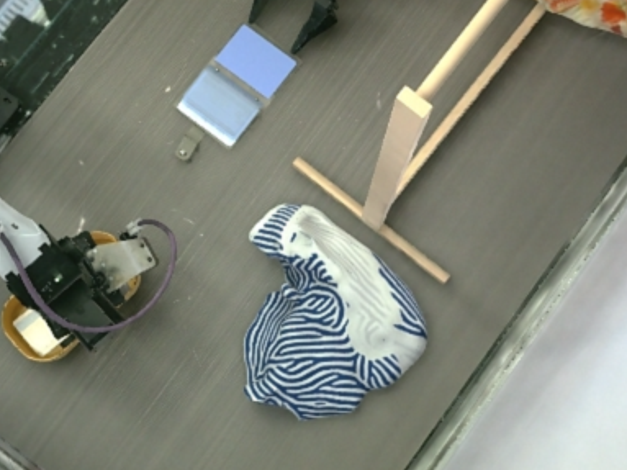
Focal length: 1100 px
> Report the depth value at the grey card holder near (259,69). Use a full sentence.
Relative to the camera, the grey card holder near (259,69) sits at a depth of 5.1 ft.
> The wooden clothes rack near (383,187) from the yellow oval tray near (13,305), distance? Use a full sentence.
A straight line from the wooden clothes rack near (383,187) to the yellow oval tray near (13,305) would be 1.8 ft long.
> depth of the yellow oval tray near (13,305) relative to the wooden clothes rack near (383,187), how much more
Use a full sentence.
From the viewpoint, the yellow oval tray near (13,305) is farther than the wooden clothes rack near (383,187) by approximately 0.8 ft.
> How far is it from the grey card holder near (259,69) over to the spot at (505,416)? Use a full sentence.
A straight line from the grey card holder near (259,69) to the spot at (505,416) would be 1.9 ft long.
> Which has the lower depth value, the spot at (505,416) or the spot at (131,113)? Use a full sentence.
Measured from the camera, the closer of the spot at (505,416) and the spot at (131,113) is the spot at (505,416).
